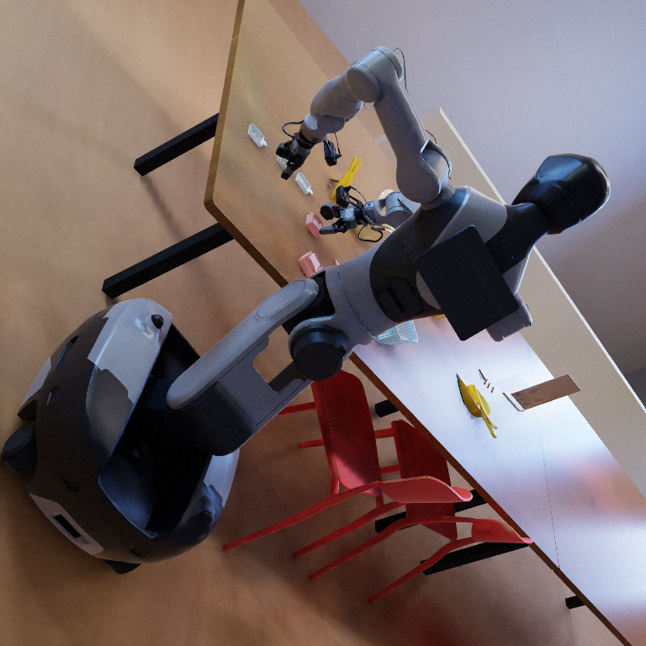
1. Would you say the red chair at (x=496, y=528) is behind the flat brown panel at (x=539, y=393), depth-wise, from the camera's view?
No
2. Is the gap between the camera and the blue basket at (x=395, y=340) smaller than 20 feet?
Yes
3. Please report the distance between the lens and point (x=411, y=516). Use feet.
12.0
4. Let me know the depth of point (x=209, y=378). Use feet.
8.7
